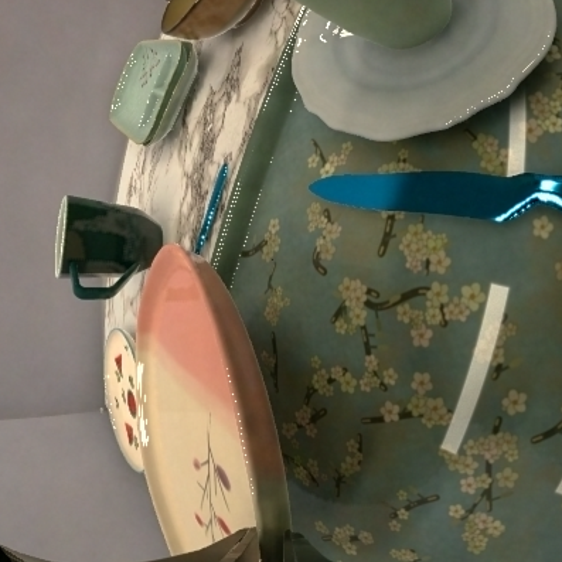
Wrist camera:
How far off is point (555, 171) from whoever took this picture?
Around 93 mm.
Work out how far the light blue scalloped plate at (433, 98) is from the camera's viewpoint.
Around 112 mm.
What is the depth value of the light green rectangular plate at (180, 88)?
Around 303 mm.
